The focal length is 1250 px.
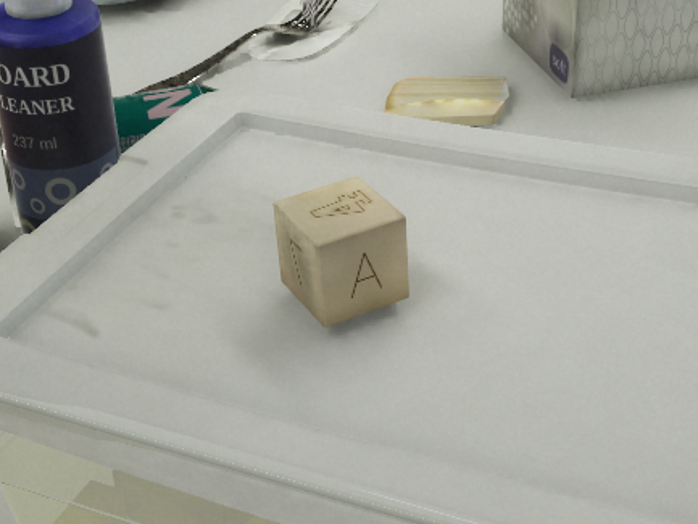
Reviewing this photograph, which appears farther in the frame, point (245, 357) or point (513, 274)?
point (513, 274)

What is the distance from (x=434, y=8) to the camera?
0.888 meters

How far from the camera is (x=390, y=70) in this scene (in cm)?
80.2

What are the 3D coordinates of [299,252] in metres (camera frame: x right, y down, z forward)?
(-0.015, -0.003, 0.371)

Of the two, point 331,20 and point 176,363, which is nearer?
point 176,363

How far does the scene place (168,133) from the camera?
47.5 centimetres

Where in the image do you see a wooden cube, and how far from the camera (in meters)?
(319, 253), 0.358 meters

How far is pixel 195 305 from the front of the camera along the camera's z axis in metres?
0.392

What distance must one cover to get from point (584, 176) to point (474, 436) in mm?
138

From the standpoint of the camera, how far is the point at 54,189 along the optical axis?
0.552 metres

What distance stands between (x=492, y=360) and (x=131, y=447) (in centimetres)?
10.6

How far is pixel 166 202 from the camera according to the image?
1.455 ft

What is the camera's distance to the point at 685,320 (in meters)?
0.372

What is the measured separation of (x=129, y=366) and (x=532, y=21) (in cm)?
49.8

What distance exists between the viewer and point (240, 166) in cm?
46.4

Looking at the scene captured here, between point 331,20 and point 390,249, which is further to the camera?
point 331,20

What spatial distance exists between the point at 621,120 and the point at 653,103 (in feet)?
0.100

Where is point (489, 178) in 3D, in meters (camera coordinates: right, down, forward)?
(0.051, -0.030, 0.450)
